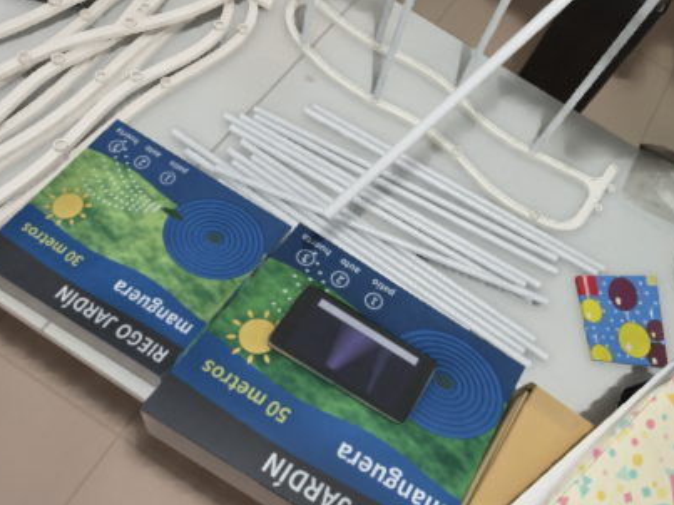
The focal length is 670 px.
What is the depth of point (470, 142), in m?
1.031
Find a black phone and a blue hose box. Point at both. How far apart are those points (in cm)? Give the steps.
Black phone: at (323, 336), depth ≈ 71.9 cm
Blue hose box: at (328, 442), depth ≈ 67.9 cm
Difference in the image plane ≈ 10.0 cm
Depth difference = 71.9 − 67.9 = 4.0 cm
Distance = √(difference in the image plane² + depth difference²) = √(10.0² + 4.0²) = 10.8 cm
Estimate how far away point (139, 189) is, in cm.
78.6
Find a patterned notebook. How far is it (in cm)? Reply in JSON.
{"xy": [648, 504], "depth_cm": 68.3}
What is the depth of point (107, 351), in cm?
74.7
